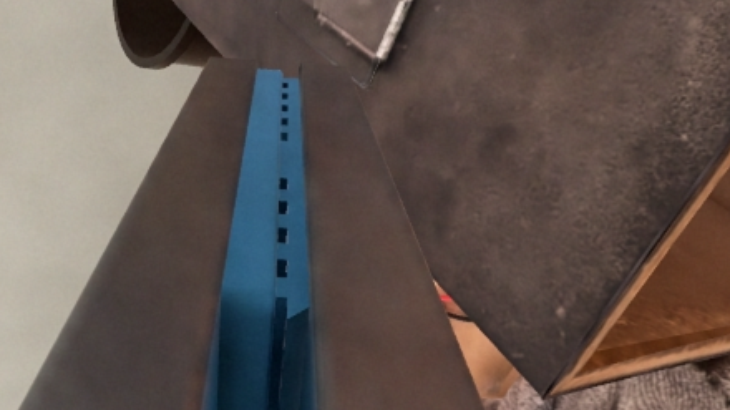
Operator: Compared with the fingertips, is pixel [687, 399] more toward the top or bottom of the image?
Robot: Bottom
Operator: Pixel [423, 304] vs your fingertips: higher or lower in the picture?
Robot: Lower
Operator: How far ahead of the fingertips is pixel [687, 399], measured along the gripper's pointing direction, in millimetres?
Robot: About 154 millimetres
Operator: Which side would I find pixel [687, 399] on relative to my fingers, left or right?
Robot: Right
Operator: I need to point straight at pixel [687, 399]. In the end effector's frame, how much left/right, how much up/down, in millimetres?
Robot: Right by 181 millimetres, then down by 183 millimetres
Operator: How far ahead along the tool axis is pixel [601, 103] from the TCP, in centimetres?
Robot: About 4.7 centimetres
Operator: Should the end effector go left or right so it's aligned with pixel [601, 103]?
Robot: Right
